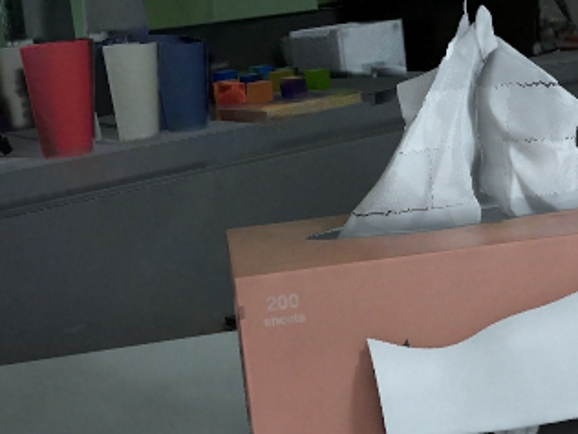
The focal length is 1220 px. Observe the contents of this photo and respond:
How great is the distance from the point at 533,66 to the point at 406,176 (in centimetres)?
8.5

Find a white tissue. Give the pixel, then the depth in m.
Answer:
[461, 103], 0.604 m

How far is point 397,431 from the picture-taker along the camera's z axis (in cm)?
54.6

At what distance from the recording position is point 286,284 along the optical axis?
0.54m

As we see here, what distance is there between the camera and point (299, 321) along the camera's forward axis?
1.795ft

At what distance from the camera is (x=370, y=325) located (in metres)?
0.55

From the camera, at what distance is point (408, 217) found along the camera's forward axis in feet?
1.95

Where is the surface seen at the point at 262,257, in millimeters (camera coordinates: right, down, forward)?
(-12, 19, 575)

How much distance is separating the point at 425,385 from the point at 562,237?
0.302 ft

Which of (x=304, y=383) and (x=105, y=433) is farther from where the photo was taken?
(x=105, y=433)

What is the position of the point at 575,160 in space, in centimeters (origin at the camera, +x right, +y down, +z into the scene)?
(14.3, -2.8, 60.2)

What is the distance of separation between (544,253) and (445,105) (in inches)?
3.80

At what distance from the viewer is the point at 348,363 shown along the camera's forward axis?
552mm

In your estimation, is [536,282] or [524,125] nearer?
[536,282]

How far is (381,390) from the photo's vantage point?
0.55 m

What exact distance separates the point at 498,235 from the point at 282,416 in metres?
0.13

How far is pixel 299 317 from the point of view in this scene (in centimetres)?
54.7

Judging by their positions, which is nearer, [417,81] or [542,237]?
[542,237]
